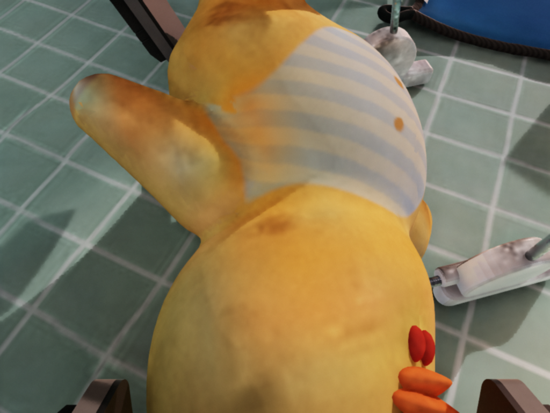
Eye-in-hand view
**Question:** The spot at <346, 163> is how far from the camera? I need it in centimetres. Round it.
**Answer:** 11 cm

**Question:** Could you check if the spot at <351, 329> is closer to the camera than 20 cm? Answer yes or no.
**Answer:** Yes

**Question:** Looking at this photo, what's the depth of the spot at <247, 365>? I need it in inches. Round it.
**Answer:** 3 in

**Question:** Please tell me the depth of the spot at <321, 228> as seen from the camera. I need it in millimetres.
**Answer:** 100 mm

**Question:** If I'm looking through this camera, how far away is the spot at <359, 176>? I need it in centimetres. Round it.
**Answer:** 12 cm

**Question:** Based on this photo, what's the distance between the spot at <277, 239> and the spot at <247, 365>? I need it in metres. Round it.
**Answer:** 0.03 m

